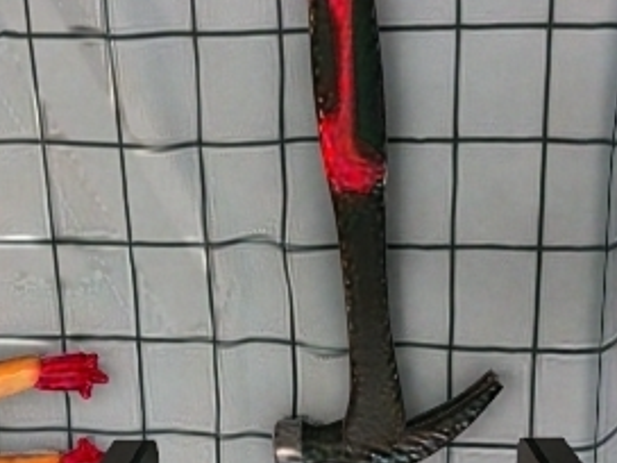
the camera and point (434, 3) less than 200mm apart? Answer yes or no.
No
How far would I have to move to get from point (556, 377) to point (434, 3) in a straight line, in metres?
It's about 0.175m.
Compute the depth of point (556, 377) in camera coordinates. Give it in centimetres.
The camera is 39.8cm from point (556, 377).
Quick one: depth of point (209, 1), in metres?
About 0.384m from the camera.
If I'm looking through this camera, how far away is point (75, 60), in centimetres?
38.7cm.
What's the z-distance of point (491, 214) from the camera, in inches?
15.3in from the camera.
